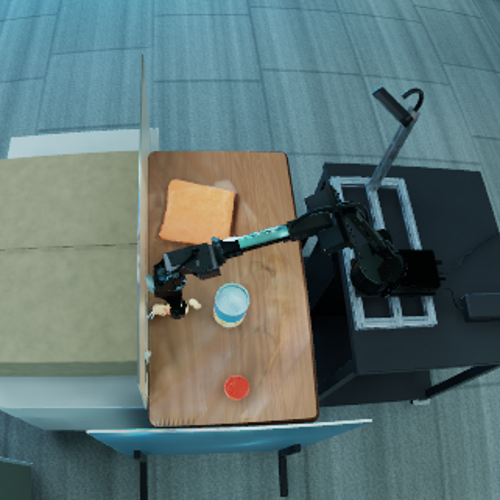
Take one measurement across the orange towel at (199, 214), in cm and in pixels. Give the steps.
Physical size ≈ 14.6 cm
Edges: (166, 208), (231, 221)
Size in pixels = √((231 − 166)² + (221 − 208)²) = 66 px
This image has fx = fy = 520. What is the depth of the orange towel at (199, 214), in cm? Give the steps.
Depth = focal length × physical size ÷ size in pixels = 520 × 14.6 ÷ 66 = 115.0 cm
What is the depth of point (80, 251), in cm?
107.4
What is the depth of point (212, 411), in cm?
98.0
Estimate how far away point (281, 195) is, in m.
1.15
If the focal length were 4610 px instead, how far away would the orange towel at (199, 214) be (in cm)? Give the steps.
Depth = focal length × physical size ÷ size in pixels = 4610 × 14.6 ÷ 66 = 1019.8 cm
